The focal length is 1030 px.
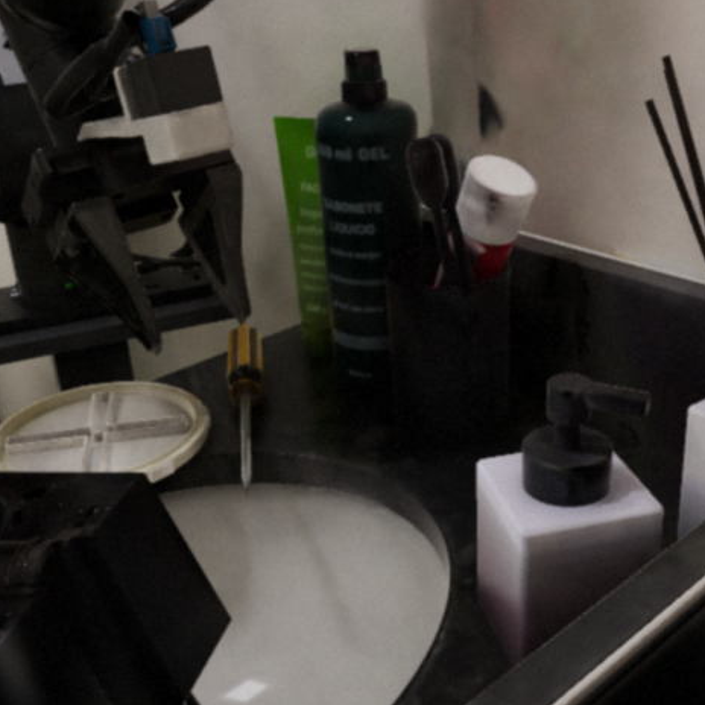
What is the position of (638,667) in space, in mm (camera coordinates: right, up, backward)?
(75, -83, -265)

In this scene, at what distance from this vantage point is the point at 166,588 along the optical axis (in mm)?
415

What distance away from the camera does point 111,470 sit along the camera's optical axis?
54.5 cm

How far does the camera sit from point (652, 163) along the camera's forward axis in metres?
0.50

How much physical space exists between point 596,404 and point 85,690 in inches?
7.98

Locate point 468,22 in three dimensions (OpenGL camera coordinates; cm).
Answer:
(6.4, 18.2, -56.7)

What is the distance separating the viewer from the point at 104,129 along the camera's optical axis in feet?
1.60

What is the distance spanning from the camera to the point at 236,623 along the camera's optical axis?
57.8 centimetres

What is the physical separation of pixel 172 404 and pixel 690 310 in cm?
29.8

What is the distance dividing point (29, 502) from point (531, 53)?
1.094ft

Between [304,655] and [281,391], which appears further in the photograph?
[281,391]

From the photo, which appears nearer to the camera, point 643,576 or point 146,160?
point 643,576

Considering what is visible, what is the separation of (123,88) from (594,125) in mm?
232

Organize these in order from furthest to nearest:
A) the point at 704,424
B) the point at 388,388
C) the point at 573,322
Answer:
the point at 388,388
the point at 573,322
the point at 704,424

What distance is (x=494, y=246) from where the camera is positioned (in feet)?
1.69

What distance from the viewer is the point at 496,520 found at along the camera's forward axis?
0.38 metres

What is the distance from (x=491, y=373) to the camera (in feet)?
1.79

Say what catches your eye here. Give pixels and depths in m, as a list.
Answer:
- yellow striped screwdriver (245,369): 0.606 m
- black toothbrush cup (471,360): 0.536 m
